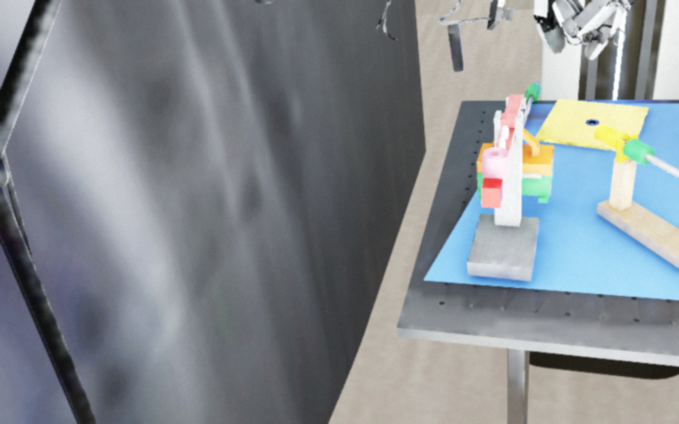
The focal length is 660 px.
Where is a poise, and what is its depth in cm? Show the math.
Pixel: (499, 159)
Endpoints: (482, 162), (509, 162)
Size in pixels = 509 - 482 = 27 px
Real size ≈ 2.3 cm
Distance = focal length × real size / size in pixels = 660 × 2.3 / 27 = 56.2 cm
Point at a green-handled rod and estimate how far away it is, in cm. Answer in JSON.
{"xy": [533, 93], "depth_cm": 97.9}
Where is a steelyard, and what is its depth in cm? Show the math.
Pixel: (507, 258)
Endpoints: (498, 278), (525, 97)
Size in pixels = √((525 - 498)² + (278 - 97)²) = 183 px
Real size ≈ 19.6 cm
Distance = focal length × real size / size in pixels = 660 × 19.6 / 183 = 70.7 cm
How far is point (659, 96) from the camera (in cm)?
124.2
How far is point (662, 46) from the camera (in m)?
1.185
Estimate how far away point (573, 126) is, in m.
0.902
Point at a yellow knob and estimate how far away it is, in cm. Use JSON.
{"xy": [610, 141], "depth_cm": 69.1}
